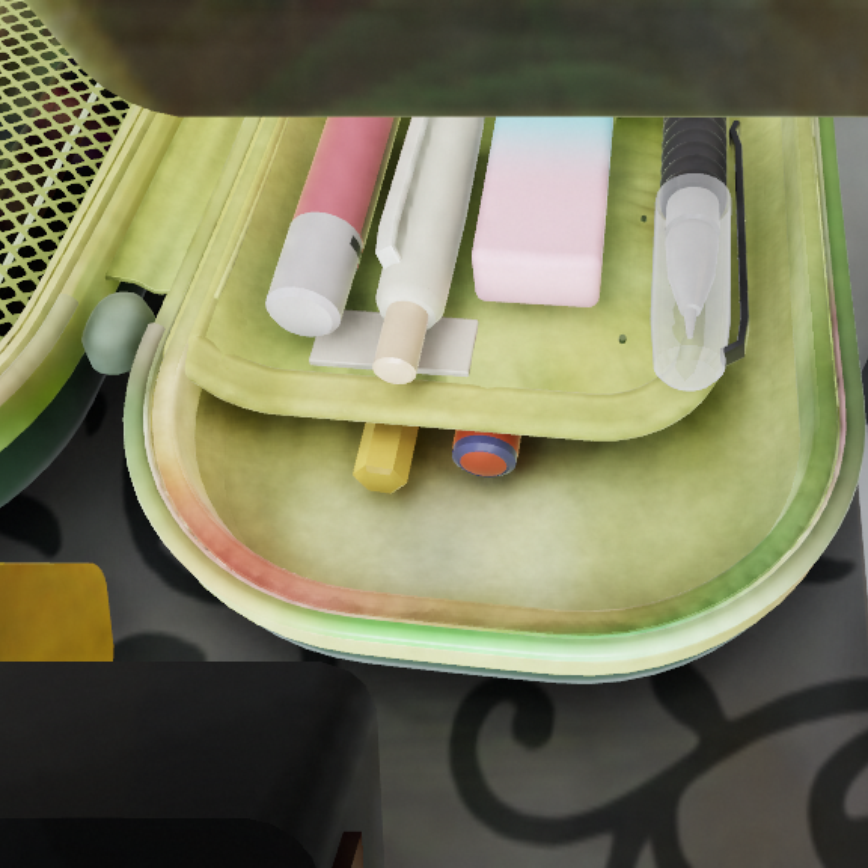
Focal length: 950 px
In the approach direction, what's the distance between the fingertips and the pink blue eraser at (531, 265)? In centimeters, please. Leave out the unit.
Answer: 3.7
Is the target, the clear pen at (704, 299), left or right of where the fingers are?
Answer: right
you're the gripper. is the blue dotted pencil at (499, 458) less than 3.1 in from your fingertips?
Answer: Yep
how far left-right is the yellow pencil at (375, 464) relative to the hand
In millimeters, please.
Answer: 18 left
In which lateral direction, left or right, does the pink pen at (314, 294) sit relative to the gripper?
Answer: left
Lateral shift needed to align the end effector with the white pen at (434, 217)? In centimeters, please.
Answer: 1.0 left
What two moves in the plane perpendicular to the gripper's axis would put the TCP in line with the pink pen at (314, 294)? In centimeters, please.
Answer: 2.7 left, 3.5 up
